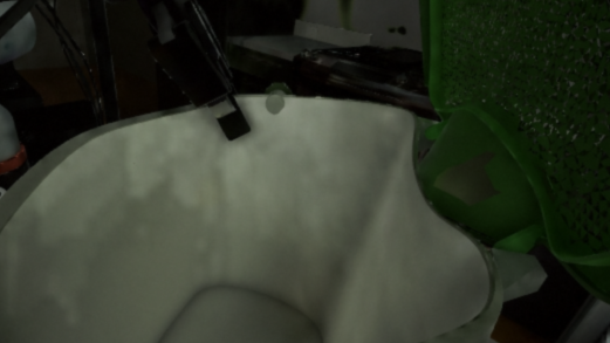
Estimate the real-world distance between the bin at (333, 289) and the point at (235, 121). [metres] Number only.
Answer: 0.176
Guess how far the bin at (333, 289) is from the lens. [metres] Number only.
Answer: 0.321
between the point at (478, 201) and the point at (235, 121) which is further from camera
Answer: point at (235, 121)
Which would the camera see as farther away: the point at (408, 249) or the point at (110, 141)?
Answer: point at (110, 141)
